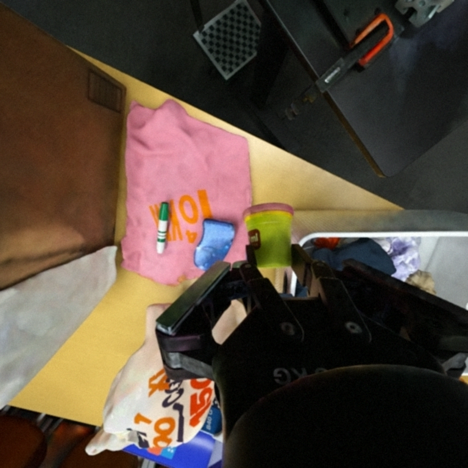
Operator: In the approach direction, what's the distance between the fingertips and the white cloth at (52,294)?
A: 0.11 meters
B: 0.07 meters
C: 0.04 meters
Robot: B
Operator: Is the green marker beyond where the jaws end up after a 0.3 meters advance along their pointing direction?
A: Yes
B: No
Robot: B
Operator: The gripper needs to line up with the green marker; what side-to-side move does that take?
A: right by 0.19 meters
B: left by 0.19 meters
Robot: B
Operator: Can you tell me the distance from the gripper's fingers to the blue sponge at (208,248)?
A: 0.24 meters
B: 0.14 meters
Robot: A
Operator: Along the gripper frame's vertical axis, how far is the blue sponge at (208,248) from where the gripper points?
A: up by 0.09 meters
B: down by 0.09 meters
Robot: B
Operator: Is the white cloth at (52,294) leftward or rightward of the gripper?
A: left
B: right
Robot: A
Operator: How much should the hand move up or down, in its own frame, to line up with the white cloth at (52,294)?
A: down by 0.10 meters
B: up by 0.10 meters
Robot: A
